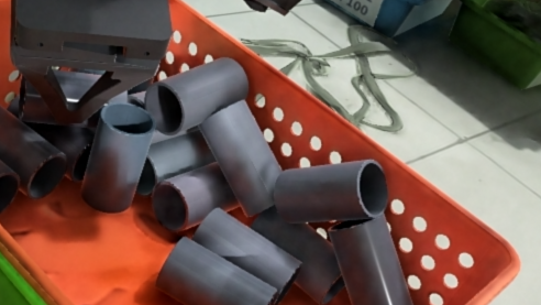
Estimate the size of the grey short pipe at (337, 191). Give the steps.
Real span ≈ 6.1 cm
Opposite edges: (274, 195), (387, 188)
Apparent span = √((387 − 274)² + (195 − 188)²) = 113 px
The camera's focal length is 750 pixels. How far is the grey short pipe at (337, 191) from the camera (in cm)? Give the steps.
Distance from the camera = focal length × real span / apparent span = 750 × 6.1 / 113 = 40.5 cm
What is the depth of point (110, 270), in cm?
39.4
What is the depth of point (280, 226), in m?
0.420
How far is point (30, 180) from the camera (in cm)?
39.8
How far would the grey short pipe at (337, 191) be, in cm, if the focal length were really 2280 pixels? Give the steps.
Distance from the camera = focal length × real span / apparent span = 2280 × 6.1 / 113 = 123.1 cm
